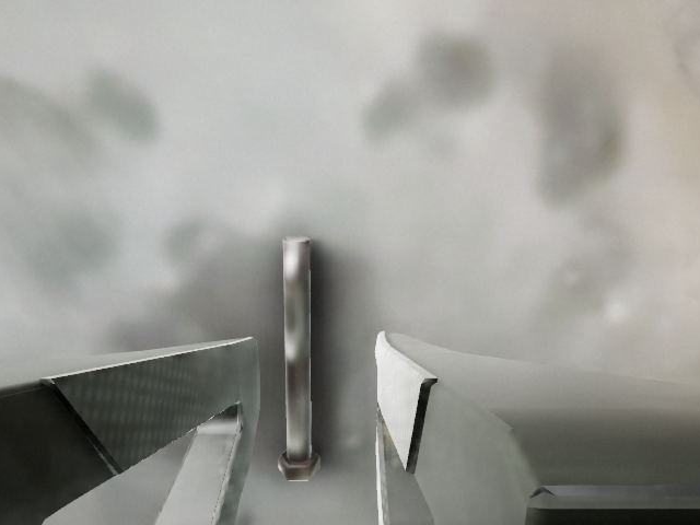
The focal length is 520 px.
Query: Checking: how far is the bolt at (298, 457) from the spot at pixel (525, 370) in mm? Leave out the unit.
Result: 82
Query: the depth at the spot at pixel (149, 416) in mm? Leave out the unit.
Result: 51
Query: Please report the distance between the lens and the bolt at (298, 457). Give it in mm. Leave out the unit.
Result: 112
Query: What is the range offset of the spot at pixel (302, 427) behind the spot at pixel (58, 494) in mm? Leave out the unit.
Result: 72
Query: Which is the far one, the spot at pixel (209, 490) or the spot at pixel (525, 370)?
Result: spot at pixel (209, 490)
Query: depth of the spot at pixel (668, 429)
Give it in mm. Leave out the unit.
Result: 21
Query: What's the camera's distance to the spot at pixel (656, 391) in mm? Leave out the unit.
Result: 30
